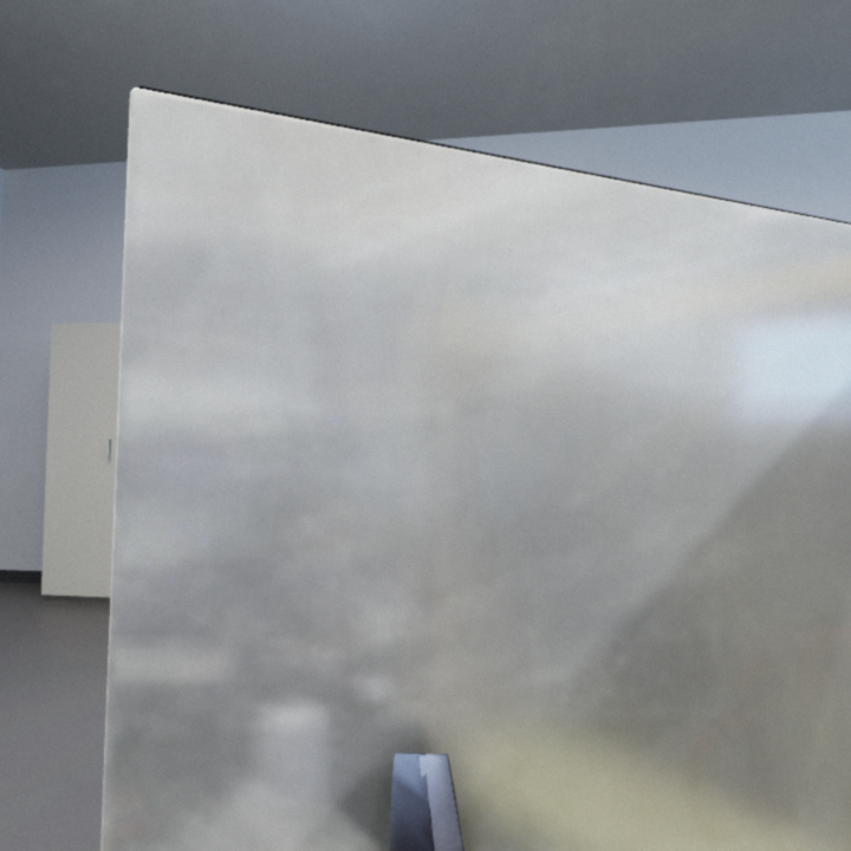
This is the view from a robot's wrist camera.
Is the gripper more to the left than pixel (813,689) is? yep
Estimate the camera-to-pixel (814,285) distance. 16cm
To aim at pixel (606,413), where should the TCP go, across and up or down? 4cm right, 7cm up
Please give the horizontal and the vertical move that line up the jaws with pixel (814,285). 11cm right, 11cm up
